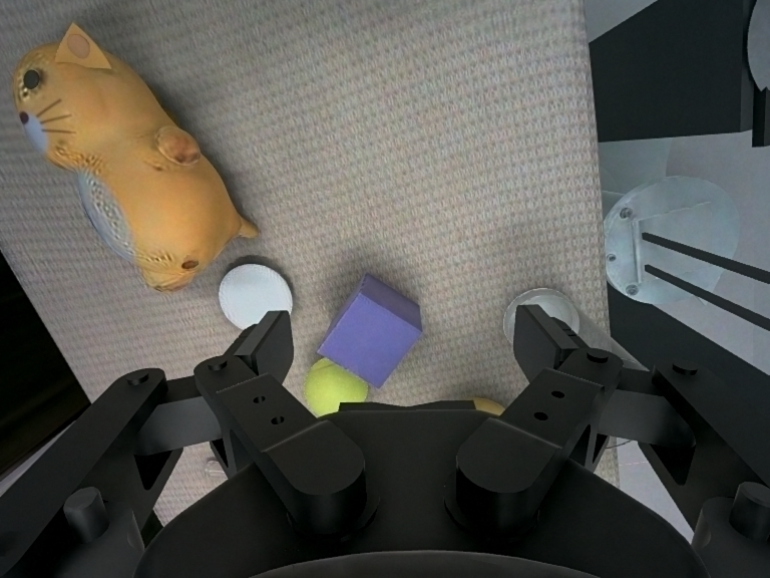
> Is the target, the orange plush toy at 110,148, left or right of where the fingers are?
Hmm, left.
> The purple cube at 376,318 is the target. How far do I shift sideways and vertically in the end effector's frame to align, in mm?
Aligning the claw with the purple cube at 376,318 in the gripper's frame takes 18 millimetres to the left and 74 millimetres down.
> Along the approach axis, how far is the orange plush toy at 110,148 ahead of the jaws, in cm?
About 16.8 centimetres, forward only.
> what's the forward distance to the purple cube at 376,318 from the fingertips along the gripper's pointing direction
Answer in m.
Approx. 0.174 metres.
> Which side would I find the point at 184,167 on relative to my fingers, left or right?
For the point at 184,167, it's left.
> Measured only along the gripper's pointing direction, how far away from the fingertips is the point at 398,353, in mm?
Close to 174 millimetres.
